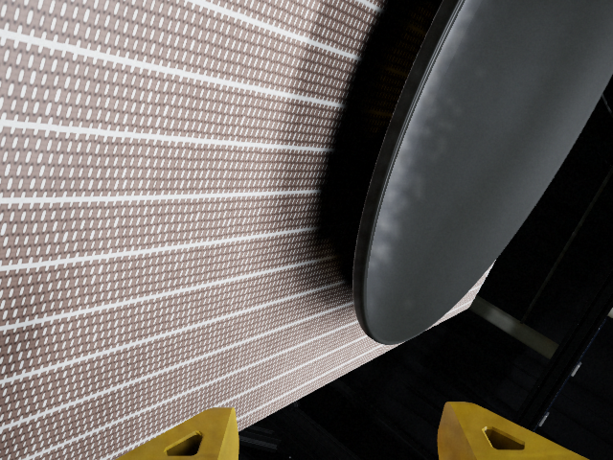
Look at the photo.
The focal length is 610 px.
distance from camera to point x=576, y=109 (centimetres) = 30
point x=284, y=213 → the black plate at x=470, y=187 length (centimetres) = 12
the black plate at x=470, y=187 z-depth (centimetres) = 26
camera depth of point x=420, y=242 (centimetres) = 23
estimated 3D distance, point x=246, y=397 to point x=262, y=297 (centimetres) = 5
